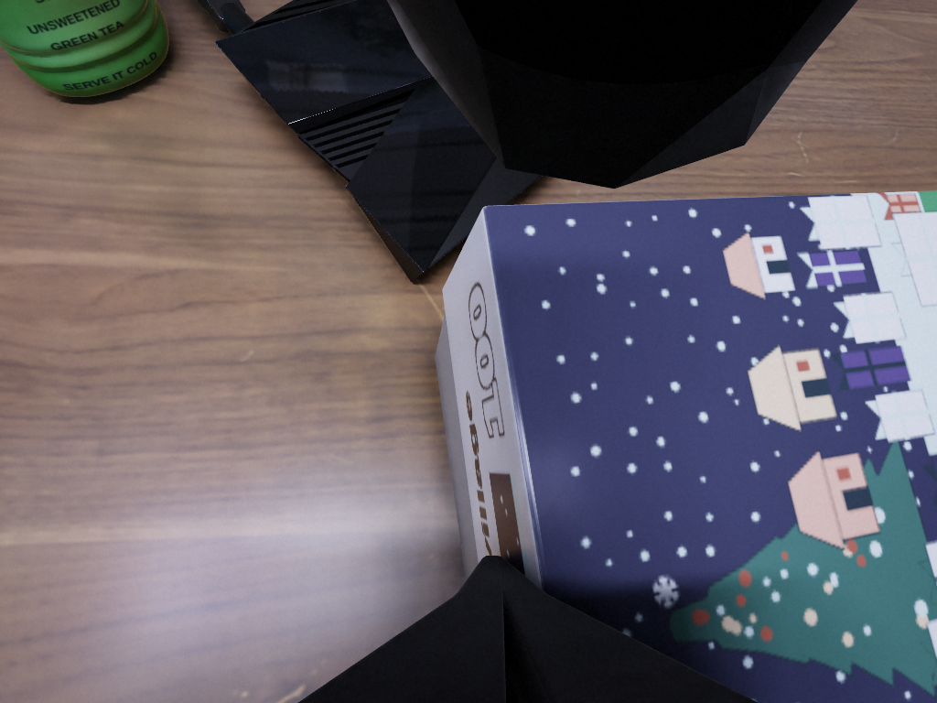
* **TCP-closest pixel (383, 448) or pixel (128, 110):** pixel (383, 448)
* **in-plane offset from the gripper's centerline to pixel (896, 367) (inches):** right 4 / up 2
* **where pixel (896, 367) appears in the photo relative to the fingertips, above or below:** above
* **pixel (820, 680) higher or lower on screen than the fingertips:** lower
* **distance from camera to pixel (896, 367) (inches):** 5
